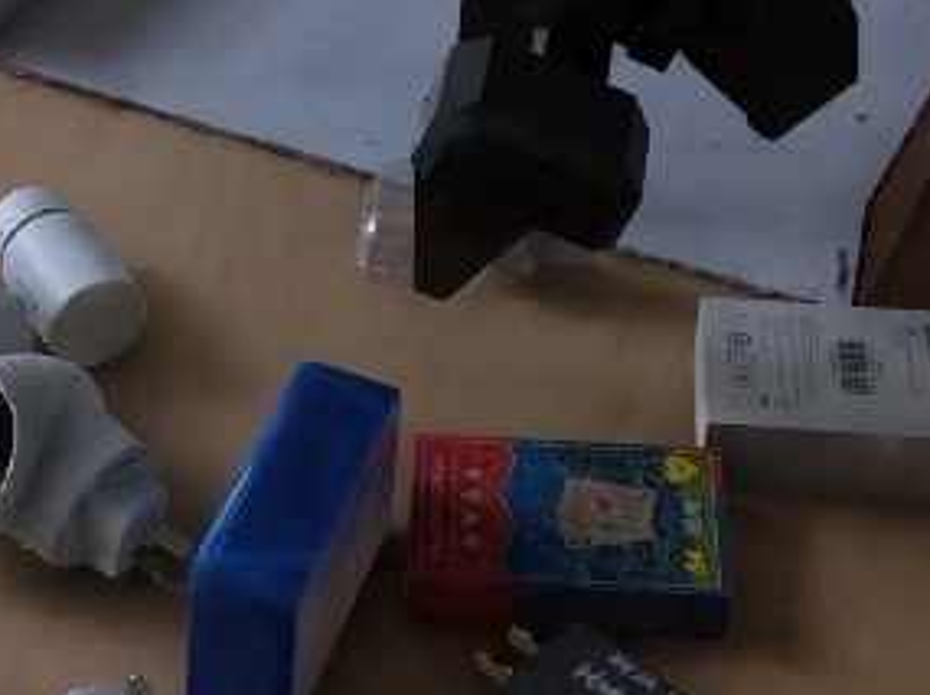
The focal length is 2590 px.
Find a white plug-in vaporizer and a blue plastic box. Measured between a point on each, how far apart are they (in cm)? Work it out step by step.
White plug-in vaporizer: at (57, 474), depth ~ 70.6 cm
Blue plastic box: at (269, 569), depth ~ 65.2 cm
Offset across the image ~ 6.2 cm
Depth offset = 70.6 - 65.2 = 5.4 cm
Total distance = sqrt(offset across the image**2 + depth offset**2) = sqrt(6.2**2 + 5.4**2) = 8.2 cm
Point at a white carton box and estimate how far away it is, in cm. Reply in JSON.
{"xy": [833, 396], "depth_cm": 75.4}
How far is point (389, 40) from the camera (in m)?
0.939
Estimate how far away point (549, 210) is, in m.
0.703
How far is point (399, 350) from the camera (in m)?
0.808
